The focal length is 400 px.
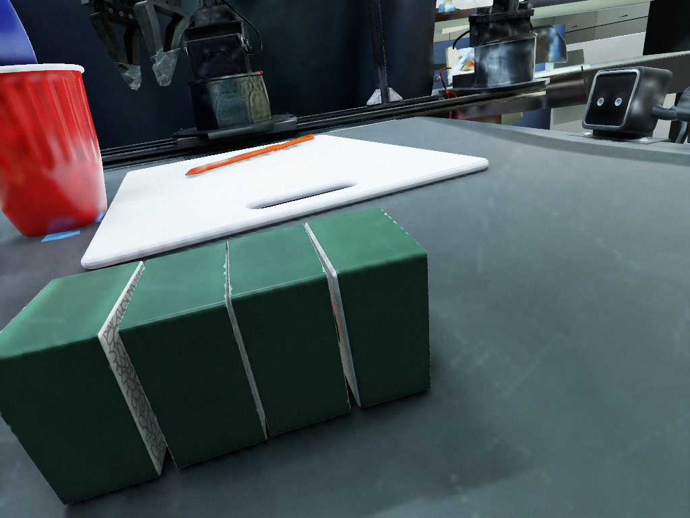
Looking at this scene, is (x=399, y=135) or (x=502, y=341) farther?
(x=399, y=135)

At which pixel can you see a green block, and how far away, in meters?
(301, 371), 0.090 meters

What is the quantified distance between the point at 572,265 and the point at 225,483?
0.14m

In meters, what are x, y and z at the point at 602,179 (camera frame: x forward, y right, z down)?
(0.241, 0.155, -0.048)

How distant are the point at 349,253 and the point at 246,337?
28 mm

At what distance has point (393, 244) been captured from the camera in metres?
0.09

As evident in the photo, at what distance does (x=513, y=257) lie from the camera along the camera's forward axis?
0.535 feet

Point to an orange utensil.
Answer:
[251, 154]

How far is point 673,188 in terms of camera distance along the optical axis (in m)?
0.21

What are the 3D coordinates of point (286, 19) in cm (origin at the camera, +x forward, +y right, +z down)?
(82.9, -12.1, -49.6)

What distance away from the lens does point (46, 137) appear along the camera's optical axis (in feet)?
0.89

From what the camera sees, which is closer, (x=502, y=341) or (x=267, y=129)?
(x=502, y=341)

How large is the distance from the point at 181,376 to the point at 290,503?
1.32 inches

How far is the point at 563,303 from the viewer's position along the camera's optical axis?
129 mm

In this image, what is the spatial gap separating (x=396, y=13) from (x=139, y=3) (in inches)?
23.87

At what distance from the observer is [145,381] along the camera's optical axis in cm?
8.0

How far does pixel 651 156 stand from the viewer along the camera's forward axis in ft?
0.86

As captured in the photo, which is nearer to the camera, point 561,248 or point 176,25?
point 561,248

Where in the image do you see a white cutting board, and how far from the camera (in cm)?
(218, 194), 31.9 cm

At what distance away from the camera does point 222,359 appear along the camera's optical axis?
3.28 inches
